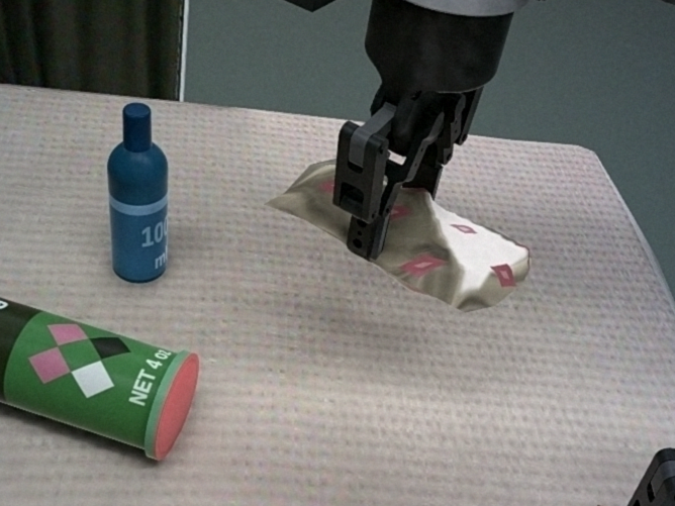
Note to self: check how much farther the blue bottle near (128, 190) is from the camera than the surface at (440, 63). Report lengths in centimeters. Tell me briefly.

Something like 17.2 centimeters.

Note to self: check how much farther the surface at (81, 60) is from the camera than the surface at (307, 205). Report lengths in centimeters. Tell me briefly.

Something like 33.8 centimeters.

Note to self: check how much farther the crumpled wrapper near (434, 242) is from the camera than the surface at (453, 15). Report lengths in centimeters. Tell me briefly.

Something like 11.1 centimeters.

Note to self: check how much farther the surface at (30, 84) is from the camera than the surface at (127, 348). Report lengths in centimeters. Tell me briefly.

Something like 34.5 centimeters.

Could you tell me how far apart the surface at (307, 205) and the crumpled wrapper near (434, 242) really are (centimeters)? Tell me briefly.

8.5 centimeters

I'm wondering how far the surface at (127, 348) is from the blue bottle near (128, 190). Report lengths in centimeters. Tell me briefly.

Roughly 12.9 centimeters.

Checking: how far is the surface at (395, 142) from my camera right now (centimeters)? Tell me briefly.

Roughly 52.2 centimeters from the viewpoint.

